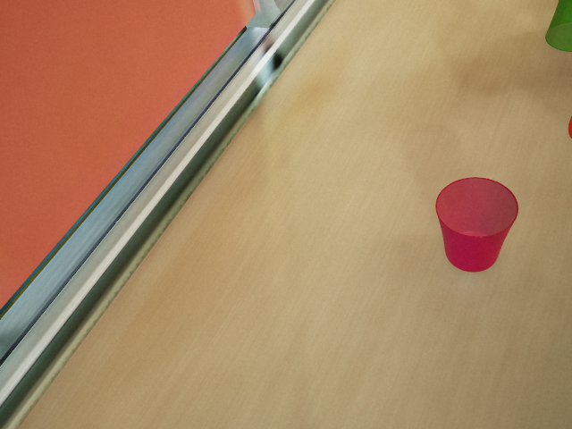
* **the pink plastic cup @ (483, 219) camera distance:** 0.545 metres
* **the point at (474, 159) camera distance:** 0.635 metres
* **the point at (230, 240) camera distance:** 0.643 metres
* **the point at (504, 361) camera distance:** 0.472 metres
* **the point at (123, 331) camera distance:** 0.593 metres
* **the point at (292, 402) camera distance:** 0.494 metres
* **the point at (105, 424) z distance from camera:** 0.524 metres
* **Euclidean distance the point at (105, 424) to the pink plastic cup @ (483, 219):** 0.464 metres
